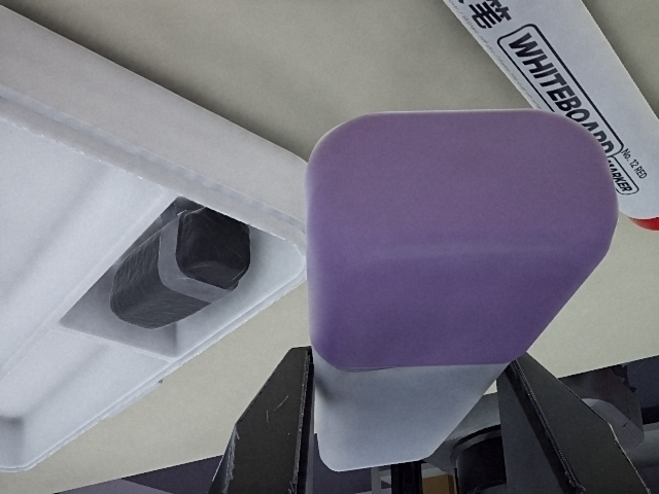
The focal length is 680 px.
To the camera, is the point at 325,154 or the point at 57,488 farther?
the point at 57,488

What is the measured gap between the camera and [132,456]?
310 millimetres

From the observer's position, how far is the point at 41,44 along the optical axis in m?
0.11

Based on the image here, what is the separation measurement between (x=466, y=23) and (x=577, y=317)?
123mm

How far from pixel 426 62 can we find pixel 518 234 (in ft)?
0.23

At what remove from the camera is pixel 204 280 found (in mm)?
140

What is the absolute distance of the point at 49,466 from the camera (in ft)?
1.06

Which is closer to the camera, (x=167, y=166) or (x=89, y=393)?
(x=167, y=166)

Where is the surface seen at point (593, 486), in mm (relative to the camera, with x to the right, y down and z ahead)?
(28, 25, 70)

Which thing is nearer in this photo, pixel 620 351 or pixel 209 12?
pixel 209 12

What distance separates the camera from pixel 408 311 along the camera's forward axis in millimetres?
64

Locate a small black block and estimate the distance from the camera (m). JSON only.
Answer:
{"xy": [182, 252], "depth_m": 0.138}

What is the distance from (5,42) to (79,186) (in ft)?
0.14

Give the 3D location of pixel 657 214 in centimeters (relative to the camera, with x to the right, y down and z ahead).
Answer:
(6.2, -0.6, 12.8)

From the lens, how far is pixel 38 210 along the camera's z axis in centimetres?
14.9

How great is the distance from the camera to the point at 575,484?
71 millimetres

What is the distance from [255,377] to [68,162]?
118 mm

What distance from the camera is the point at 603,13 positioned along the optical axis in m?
0.11
